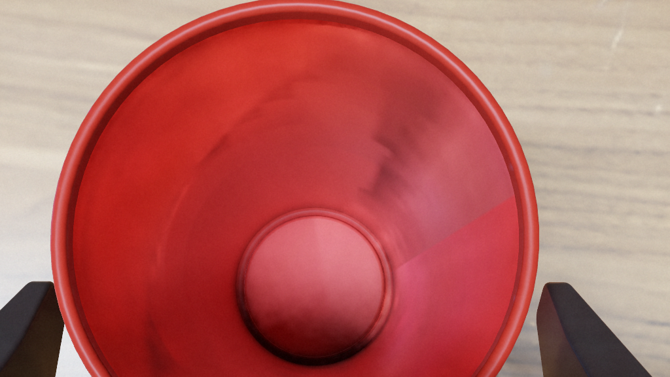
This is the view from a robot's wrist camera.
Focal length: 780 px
How far away does pixel (149,175) sit from the point where this was shot?
Estimated at 153mm.
what's the real distance pixel (149,175) to pixel (360,158)
Approximately 61mm.
How do pixel (211,124) and pixel (534,370) compare, which is closer to the camera?
Pixel (211,124) is closest.
Find the depth of pixel (256,89).
Around 157mm.
Taking 58mm as the threshold, is pixel (2,321) beyond it from the camera? Yes or no?
yes
For this image, determine the depth of pixel (360,158).
Approximately 196mm.
